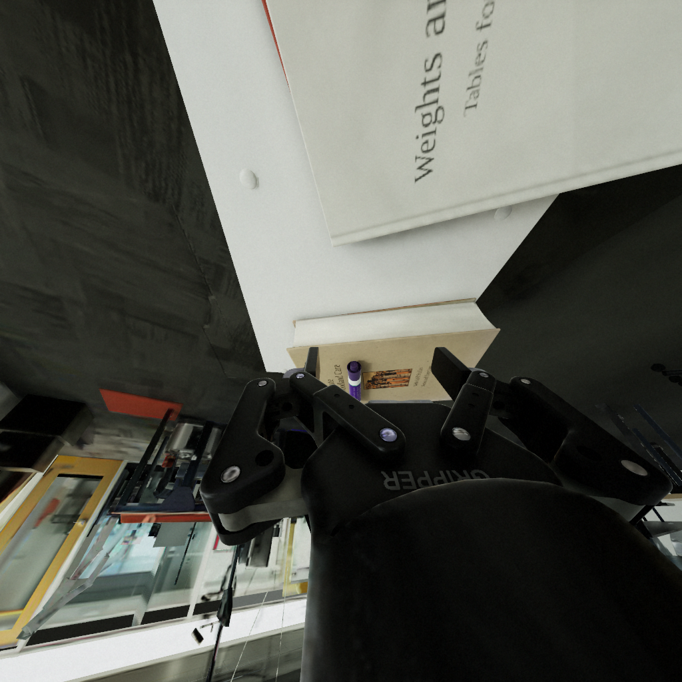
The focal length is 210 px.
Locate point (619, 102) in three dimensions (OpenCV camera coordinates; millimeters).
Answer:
(147, -126, 112)

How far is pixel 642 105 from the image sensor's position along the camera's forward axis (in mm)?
113

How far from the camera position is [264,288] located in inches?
10.00

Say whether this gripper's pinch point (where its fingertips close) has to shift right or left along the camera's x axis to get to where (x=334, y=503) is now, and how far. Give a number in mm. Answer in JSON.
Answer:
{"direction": "left", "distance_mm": 29}

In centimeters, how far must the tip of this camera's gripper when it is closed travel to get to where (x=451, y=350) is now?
13.9

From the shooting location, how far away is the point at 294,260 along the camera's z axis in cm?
22.7

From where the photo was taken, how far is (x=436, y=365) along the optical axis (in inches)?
6.12

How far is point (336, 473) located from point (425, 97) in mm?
179

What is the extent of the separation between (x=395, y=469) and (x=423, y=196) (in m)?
0.163

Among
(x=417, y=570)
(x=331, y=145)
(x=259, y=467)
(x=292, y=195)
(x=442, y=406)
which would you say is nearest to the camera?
(x=417, y=570)

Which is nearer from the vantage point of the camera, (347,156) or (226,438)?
(226,438)

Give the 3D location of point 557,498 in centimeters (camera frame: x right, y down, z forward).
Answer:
(3.6, 2.7, 3.6)

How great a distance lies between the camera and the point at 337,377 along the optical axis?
0.305m

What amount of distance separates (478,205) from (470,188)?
1.5cm

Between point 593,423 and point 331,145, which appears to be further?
point 331,145

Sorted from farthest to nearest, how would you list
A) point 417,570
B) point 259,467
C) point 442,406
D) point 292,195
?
point 292,195, point 442,406, point 259,467, point 417,570

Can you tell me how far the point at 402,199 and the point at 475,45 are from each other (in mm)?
65

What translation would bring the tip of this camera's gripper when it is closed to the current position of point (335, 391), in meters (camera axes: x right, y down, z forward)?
(-0.029, 0.015, -0.079)

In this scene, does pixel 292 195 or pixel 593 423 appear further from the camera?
pixel 292 195

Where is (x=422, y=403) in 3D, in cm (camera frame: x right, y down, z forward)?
(3.7, 2.9, 9.7)

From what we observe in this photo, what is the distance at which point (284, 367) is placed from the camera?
15.34 inches

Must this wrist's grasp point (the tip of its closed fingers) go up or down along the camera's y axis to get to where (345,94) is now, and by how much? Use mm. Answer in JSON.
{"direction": "up", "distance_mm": 134}

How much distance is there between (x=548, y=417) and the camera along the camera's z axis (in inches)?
3.62

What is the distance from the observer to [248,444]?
0.073m

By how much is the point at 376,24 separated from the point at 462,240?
0.163 meters

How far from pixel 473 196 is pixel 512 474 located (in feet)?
0.539

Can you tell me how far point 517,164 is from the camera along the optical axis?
13.1 cm
